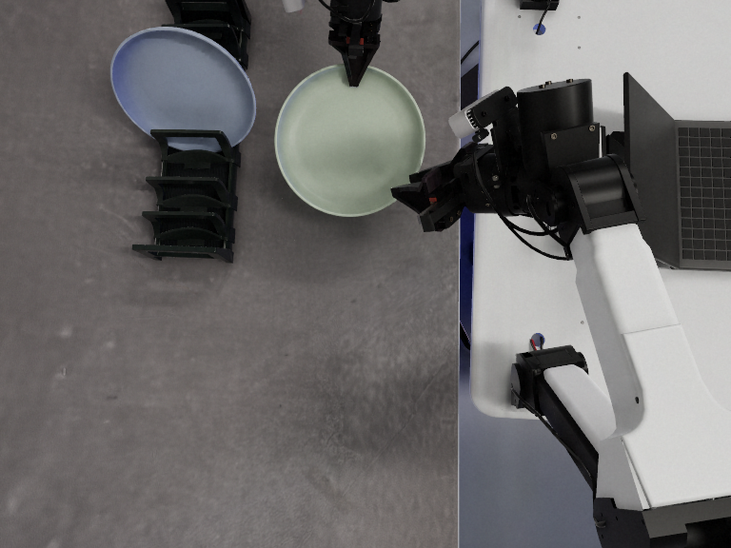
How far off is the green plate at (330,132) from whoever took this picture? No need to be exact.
76 cm.
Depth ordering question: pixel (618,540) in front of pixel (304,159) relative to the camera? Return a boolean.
True
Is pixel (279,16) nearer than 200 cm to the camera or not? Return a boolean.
True
